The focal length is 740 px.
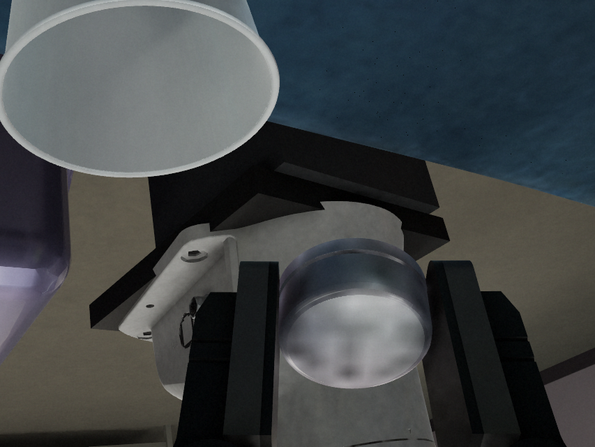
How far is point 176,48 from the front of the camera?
246 mm

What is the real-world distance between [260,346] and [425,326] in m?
0.031

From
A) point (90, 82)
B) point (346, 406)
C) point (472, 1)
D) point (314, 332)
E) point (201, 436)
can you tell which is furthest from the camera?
point (346, 406)

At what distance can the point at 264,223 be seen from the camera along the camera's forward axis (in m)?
0.440

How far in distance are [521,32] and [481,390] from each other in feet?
0.937

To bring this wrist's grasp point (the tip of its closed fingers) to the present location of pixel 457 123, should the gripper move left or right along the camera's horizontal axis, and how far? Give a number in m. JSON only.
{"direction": "right", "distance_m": 0.080}

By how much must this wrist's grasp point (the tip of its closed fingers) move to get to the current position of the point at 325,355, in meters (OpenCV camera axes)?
(-0.005, 0.006, 0.000)

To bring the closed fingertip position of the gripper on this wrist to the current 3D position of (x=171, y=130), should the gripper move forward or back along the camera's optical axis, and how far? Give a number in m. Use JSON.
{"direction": "forward", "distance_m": 0.106}

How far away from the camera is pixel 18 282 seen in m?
0.432

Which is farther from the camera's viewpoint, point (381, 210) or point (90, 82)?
point (381, 210)

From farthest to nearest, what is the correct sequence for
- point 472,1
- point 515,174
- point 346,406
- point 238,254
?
point 515,174 > point 238,254 > point 346,406 > point 472,1

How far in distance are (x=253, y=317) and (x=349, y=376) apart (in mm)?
27

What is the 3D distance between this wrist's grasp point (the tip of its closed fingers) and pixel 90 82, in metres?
0.144

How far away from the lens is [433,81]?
0.377m

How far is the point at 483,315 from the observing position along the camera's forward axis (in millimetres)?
118

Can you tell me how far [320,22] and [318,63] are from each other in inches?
1.08

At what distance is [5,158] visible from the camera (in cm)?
45.0

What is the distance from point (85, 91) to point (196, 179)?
257mm

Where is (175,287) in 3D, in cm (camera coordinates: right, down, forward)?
(-8.1, 4.2, 49.2)

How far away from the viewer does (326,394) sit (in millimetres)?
405

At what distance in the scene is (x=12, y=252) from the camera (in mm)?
426

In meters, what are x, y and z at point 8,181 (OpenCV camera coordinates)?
(-0.174, -0.025, 0.444)

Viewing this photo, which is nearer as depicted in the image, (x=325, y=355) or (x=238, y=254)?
(x=325, y=355)

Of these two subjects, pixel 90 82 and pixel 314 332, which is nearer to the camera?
pixel 314 332

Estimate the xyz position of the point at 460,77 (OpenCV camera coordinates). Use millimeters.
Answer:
(83, -74, 378)

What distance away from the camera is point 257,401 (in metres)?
0.105

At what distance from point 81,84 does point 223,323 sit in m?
0.139
